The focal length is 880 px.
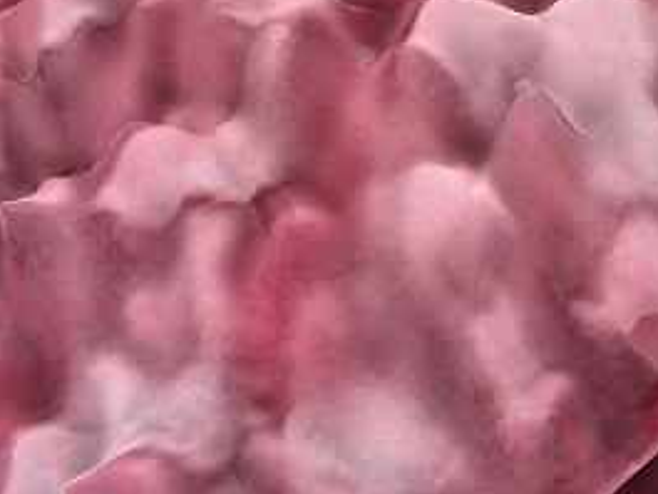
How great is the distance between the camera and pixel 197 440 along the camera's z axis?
0.103m

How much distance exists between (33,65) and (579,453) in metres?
0.081

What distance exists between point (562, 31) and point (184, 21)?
46 millimetres

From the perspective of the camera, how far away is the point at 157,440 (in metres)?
0.102

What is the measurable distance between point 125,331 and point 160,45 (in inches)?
1.36

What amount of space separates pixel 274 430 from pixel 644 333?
0.042 m

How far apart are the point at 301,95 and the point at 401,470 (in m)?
0.043

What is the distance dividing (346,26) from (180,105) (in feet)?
0.074

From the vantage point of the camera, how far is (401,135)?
0.098m

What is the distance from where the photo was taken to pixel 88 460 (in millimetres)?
109

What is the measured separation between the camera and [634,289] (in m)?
0.094

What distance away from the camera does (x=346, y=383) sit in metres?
0.096

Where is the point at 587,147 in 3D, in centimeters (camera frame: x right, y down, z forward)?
(2.9, -1.1, 9.6)

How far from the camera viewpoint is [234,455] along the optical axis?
0.102 m

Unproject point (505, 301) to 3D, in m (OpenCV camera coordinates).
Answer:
(0.019, 0.006, 0.093)

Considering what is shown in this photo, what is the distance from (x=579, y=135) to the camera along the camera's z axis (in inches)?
3.79

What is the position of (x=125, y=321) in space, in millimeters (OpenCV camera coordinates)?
(-23, 8, 108)

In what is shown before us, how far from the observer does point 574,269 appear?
9.7 cm
